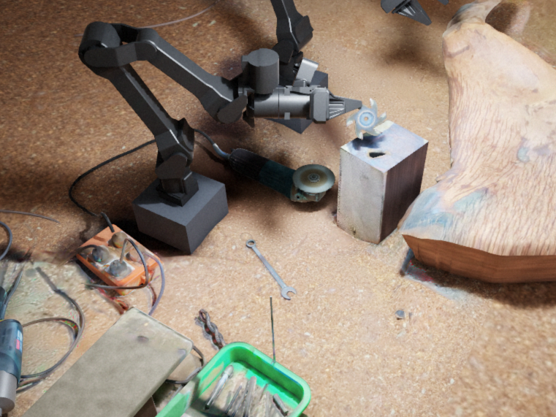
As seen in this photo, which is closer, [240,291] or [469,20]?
[240,291]

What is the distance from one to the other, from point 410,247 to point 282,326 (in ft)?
0.970

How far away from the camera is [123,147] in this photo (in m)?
1.771

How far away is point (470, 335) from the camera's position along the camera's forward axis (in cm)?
131.5

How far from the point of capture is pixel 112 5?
7.441ft

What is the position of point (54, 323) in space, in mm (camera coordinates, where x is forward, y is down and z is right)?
(1412, 226, -440)

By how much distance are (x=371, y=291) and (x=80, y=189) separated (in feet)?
2.374

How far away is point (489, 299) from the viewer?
135.7 cm

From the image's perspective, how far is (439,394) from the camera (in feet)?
4.116

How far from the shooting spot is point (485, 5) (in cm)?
175.7

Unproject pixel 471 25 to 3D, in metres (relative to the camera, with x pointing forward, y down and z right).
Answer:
(1.662, -0.432, 0.456)

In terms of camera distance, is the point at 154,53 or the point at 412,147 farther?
the point at 412,147

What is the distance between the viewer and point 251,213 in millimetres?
1580

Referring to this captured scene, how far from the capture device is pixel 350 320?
4.491 ft

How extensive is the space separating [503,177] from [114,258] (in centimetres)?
80.4

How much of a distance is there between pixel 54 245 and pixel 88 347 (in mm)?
285

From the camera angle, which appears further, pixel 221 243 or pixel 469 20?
pixel 469 20
